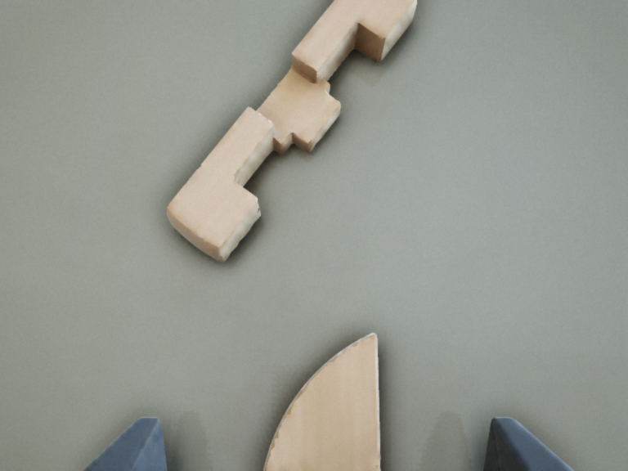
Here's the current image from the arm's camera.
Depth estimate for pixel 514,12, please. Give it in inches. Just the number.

5.5

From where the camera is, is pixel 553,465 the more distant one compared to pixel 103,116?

No

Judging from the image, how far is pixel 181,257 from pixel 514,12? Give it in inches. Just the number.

3.0

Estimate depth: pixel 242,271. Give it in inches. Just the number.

5.0

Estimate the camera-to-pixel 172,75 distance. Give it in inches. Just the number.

5.3

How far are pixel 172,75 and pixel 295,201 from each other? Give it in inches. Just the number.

1.3

